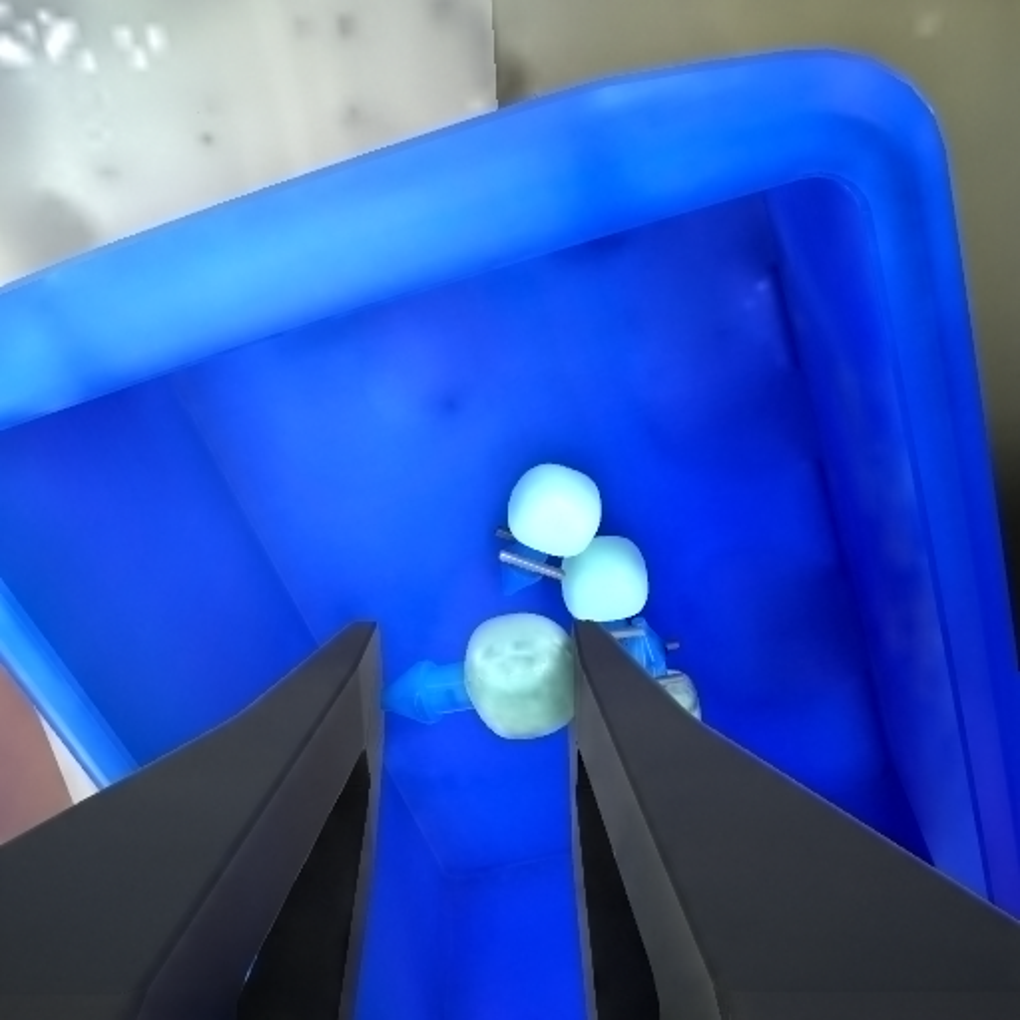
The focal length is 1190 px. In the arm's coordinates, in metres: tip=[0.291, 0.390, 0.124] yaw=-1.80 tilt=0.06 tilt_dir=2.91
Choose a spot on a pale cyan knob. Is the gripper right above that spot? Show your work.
Pale cyan knob: at (566, 501)
Going straight down, the gripper lands at: (483, 459)
Error right in the picture ≈ 0.012 m
Error up in the picture ≈ -0.001 m
Picture right, in the arm's axes = (cos(yaw), sin(yaw)) = (cos(-1.80), sin(-1.80)) = (-0.227, -0.974)
Picture up, in the arm's axes = (-sin(yaw), cos(yaw)) = (0.974, -0.227)
Move = error right × picture right + error up × picture up = 0.012 × (-0.227, -0.974) + (-0.001) × (0.974, -0.227) = (-0.004, -0.011) m
Target = tip + move = (0.291, 0.390) + (-0.004, -0.011) = (0.287, 0.379) m
Length of the move = √((-0.004)² + (-0.011)²) = 0.012 m
Lined up (within 0.02 m)? 0.012 < 0.02, so yes
